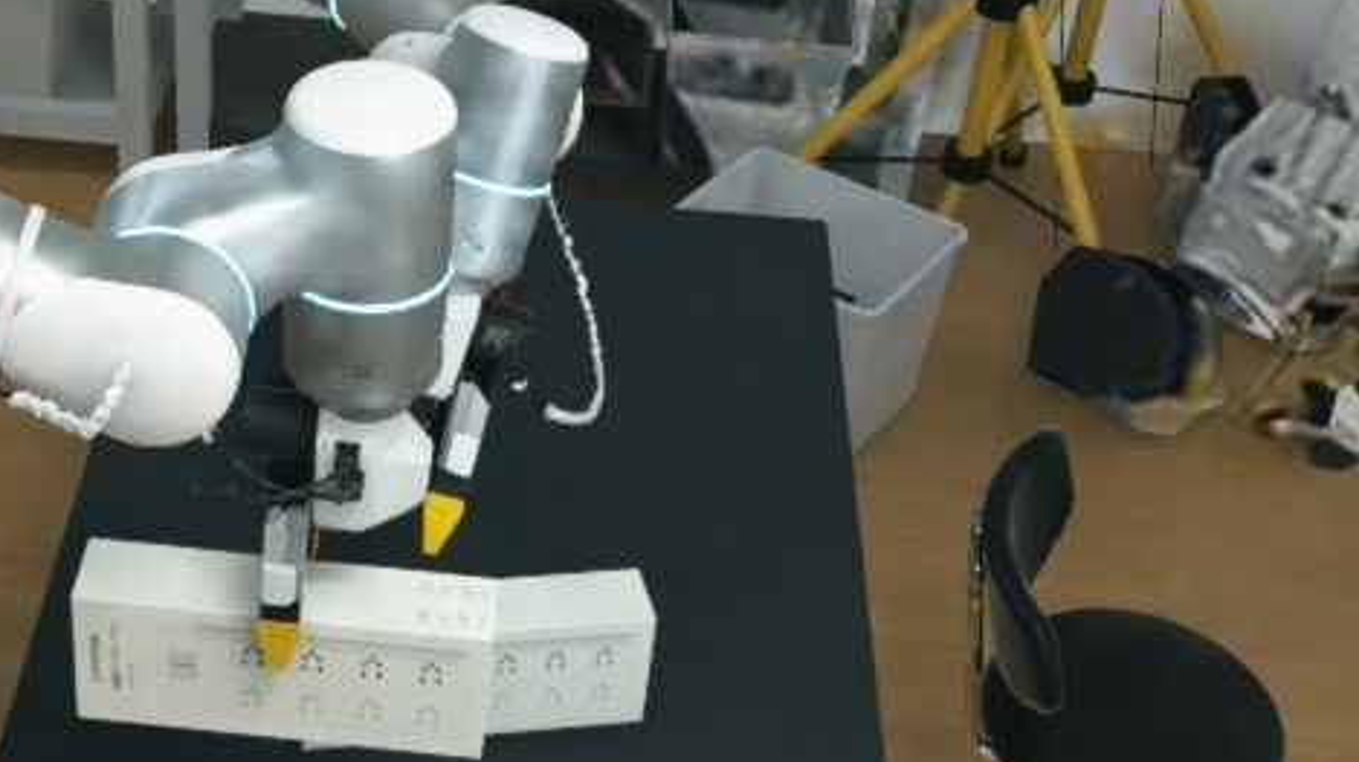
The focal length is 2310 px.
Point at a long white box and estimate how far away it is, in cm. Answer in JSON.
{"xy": [169, 670], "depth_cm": 155.0}
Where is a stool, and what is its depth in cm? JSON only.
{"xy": [1128, 691], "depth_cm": 242.6}
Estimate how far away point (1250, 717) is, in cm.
240.7
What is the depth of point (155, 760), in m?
1.822
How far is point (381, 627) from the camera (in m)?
1.510
